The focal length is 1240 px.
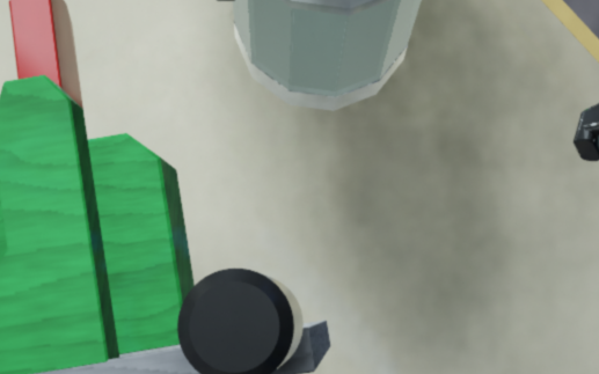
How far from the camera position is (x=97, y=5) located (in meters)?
0.357

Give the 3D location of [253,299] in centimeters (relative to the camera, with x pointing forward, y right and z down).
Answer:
(13.6, -0.5, 1.2)

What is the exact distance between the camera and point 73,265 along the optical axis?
16.6cm

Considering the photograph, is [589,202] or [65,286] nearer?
[65,286]

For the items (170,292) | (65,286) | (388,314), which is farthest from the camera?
(388,314)

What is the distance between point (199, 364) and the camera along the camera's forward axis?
137mm

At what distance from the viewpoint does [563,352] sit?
1.120ft

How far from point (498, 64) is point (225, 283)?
22.7 centimetres

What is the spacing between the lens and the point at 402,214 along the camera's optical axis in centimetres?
34.7

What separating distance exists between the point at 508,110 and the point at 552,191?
26 millimetres

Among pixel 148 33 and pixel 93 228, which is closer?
pixel 93 228

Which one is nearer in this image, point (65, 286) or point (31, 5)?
point (65, 286)

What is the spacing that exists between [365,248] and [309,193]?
0.86 inches

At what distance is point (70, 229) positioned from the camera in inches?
6.55

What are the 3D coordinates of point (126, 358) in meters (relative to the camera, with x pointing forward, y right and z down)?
(0.164, -0.023, 0.023)

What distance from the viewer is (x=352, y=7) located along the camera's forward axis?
224mm

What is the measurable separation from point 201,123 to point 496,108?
3.30 inches

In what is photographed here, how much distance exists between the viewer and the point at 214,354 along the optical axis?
13.6cm

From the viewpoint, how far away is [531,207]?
13.61 inches

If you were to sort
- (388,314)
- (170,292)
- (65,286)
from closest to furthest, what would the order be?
(65,286)
(170,292)
(388,314)

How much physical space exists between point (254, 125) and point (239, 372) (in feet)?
0.719

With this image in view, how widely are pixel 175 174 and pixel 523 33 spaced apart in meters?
0.129

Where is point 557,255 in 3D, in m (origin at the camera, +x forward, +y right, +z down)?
(0.344, 0.072, 0.019)
